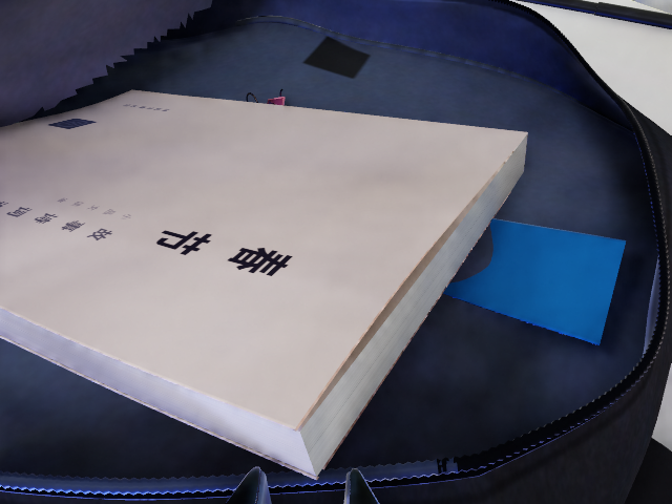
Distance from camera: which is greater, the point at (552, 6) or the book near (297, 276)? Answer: point at (552, 6)
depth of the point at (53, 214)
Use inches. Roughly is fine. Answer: 7
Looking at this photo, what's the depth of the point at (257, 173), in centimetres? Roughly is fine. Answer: 20
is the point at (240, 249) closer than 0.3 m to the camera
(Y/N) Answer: Y
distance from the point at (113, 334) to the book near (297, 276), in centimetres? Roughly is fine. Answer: 4
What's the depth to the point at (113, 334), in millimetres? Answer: 129
